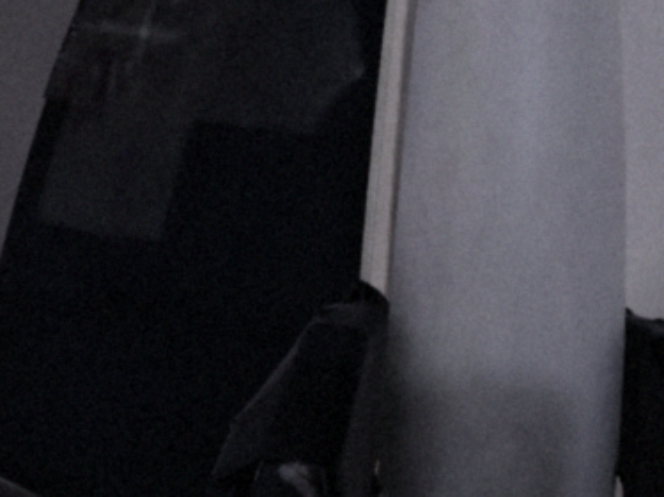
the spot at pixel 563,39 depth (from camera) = 0.081 m
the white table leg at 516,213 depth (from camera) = 0.080 m
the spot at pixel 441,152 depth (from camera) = 0.087 m
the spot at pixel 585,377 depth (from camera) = 0.079 m
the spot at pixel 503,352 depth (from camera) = 0.079 m
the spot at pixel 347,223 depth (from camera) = 0.207 m
